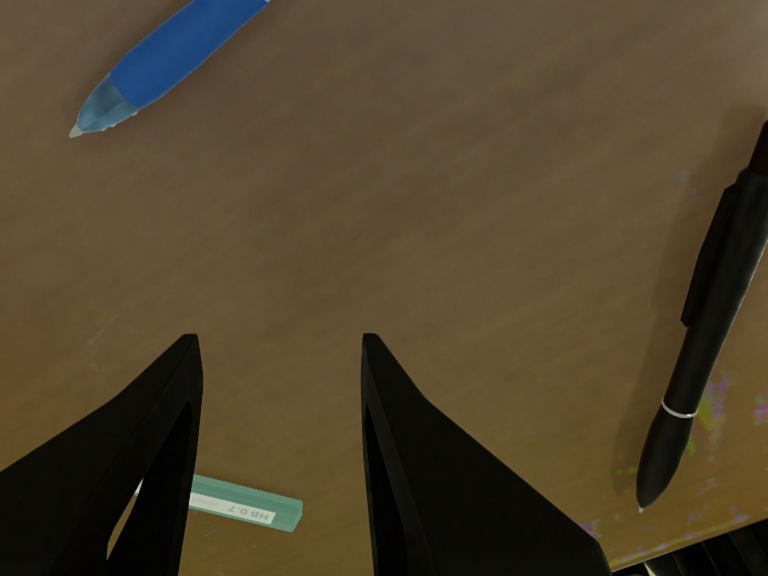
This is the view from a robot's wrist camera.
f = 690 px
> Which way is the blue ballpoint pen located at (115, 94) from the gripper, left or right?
Left.
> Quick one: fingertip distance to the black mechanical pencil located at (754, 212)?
0.119 metres.
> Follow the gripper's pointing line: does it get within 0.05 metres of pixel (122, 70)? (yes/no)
No.
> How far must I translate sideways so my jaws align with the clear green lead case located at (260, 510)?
0.012 metres left.
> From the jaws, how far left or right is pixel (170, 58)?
0.023 metres left.
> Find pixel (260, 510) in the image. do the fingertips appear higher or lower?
Higher.
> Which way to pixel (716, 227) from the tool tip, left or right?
Right.
